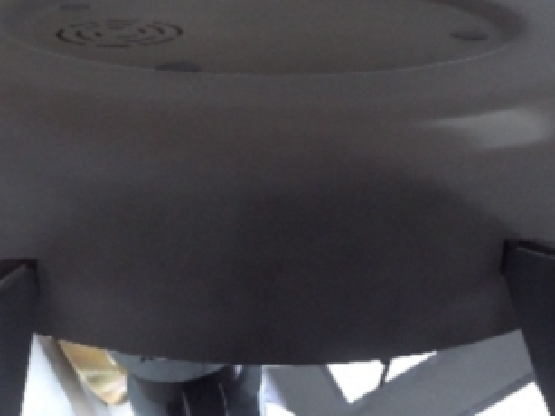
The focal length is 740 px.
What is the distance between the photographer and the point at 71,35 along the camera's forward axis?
154mm

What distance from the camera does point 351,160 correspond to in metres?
0.099

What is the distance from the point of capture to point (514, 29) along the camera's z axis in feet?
0.529

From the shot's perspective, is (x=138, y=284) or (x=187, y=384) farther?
(x=187, y=384)

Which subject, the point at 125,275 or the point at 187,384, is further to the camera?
the point at 187,384

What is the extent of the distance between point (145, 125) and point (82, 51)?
0.049 metres

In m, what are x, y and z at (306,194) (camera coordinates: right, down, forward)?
(0.004, -0.002, 0.098)

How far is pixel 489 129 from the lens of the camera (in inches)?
4.17

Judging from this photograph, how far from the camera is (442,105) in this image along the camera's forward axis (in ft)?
0.351

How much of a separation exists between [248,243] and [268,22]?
8.5cm

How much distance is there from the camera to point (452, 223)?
105 millimetres

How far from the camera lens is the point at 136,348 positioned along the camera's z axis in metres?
0.108

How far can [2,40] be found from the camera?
0.136 m

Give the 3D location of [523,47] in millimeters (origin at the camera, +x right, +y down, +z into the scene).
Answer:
(45, -29, 140)

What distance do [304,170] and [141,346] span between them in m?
0.036
